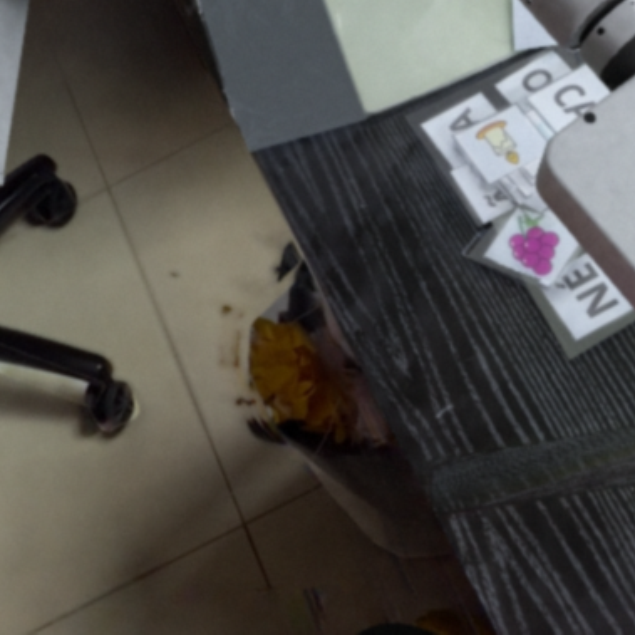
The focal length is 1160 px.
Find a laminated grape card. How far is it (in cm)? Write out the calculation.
Position in the image: (538, 247)
Edge pixels: (487, 231), (567, 274)
Span in the image = sqrt((567 - 487)^2 + (274 - 231)^2) = 91 px
Physical span ≈ 6.1 cm
Depth = focal length * physical span / span in the image = 1160 * 6.1 / 91 = 77.8 cm
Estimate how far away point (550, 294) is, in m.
0.731
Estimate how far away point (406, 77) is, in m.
0.839
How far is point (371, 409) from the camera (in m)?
1.129
